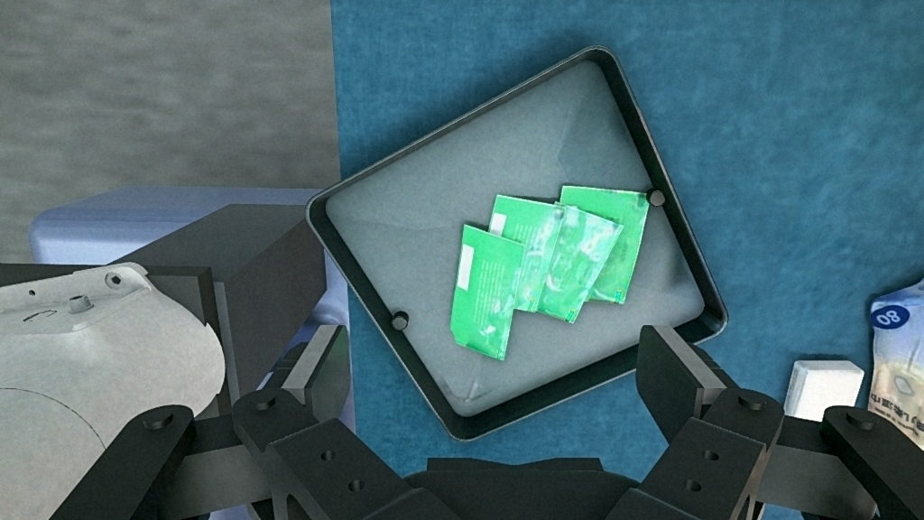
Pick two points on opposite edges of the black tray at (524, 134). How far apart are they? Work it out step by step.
Physical size ≈ 28.0 cm
Edge pixels: (377, 328), (671, 181)
Apparent size = √((671 - 377)² + (328 - 181)²) = 329 px
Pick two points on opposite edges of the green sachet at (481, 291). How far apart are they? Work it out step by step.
Physical size ≈ 5.5 cm
Edge pixels: (455, 287), (515, 298)
Apparent size = √((515 - 455)² + (298 - 287)²) = 61 px
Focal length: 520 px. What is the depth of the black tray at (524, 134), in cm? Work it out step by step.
Depth = focal length × physical size / apparent size = 520 × 28.0 / 329 = 44.3 cm
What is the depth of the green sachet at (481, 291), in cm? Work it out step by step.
Depth = focal length × physical size / apparent size = 520 × 5.5 / 61 = 46.9 cm
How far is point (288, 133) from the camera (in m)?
1.156
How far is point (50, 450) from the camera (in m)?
0.319
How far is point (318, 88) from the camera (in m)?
1.126
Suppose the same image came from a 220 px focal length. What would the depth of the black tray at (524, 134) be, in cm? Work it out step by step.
Depth = focal length × physical size / apparent size = 220 × 28.0 / 329 = 18.7 cm
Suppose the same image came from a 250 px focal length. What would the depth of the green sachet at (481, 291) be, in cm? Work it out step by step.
Depth = focal length × physical size / apparent size = 250 × 5.5 / 61 = 22.5 cm
